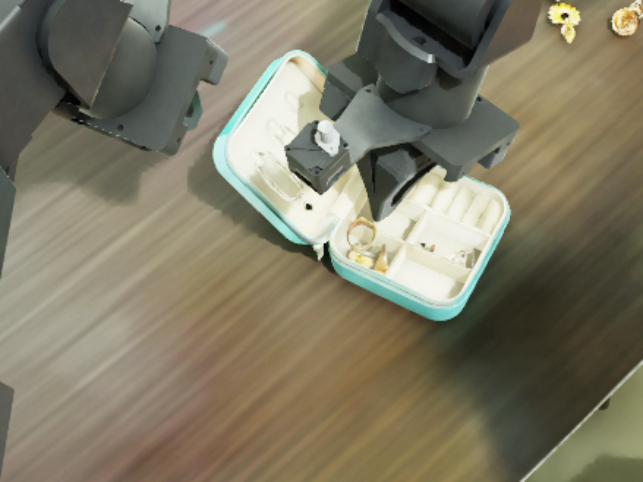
* **estimated 3D distance, the silver necklace at pixel x=309, y=205 to the gold earring at pixel x=621, y=19:** 29.6 cm
* **the silver necklace at pixel x=309, y=205 depth value:** 62.4 cm
* **the spot at x=375, y=284/the gold earring at pixel x=621, y=19 farther from lens:** The gold earring at pixel x=621, y=19
* **the spot at x=413, y=69 camera depth:** 50.3 cm
* **the spot at x=144, y=68 depth value:** 49.7 cm
* **the spot at x=283, y=88 camera depth:** 61.8 cm
* **depth to the spot at x=503, y=32:** 48.1 cm
* **the spot at x=506, y=41 depth from viewpoint:** 49.2 cm
